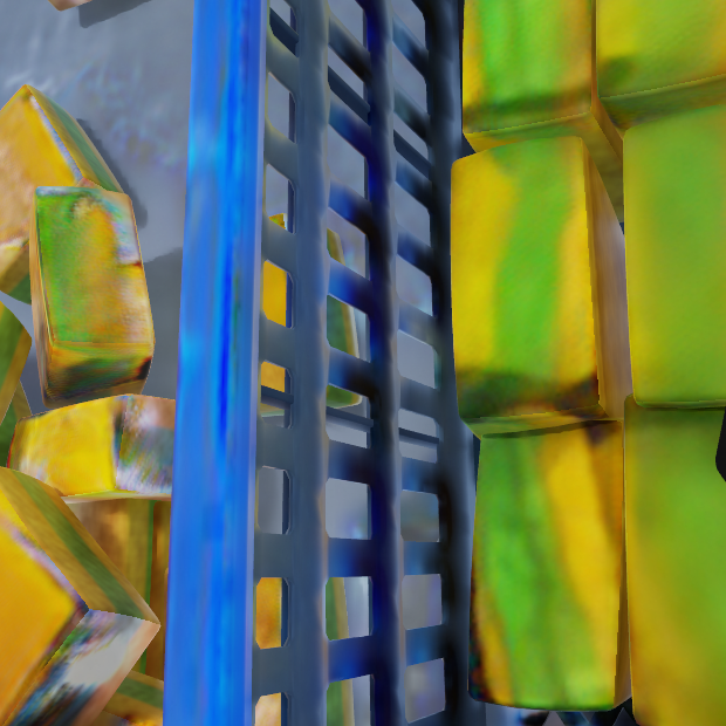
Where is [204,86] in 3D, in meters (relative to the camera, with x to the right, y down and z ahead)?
(-0.038, -0.067, 0.242)

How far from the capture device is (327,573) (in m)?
0.245

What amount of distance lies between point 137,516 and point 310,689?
5.46 inches

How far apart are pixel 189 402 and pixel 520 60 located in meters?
0.126

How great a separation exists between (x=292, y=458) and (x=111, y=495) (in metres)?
0.127

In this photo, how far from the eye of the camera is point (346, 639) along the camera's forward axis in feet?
0.815

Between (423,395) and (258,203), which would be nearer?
(258,203)

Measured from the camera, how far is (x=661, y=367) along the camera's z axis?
0.229 metres

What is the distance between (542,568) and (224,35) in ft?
0.485

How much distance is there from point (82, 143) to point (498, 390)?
0.917ft

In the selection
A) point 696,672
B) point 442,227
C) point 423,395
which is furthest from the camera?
point 442,227

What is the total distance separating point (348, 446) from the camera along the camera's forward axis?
26.3 cm

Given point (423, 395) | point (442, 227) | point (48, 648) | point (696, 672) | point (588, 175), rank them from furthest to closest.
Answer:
point (442, 227) > point (423, 395) > point (48, 648) > point (588, 175) > point (696, 672)

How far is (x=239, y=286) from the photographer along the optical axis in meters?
0.227

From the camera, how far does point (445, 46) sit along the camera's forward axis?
1.189 ft

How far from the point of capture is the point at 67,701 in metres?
0.288

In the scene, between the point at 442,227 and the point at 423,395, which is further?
the point at 442,227

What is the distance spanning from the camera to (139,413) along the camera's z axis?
336 mm

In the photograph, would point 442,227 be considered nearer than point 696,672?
No

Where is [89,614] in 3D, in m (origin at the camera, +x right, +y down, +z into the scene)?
(-0.077, 0.070, 0.279)

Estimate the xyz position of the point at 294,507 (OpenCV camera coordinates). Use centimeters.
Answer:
(-1.6, 3.4, 23.7)

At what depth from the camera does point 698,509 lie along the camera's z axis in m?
0.221

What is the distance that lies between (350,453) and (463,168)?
8.0cm
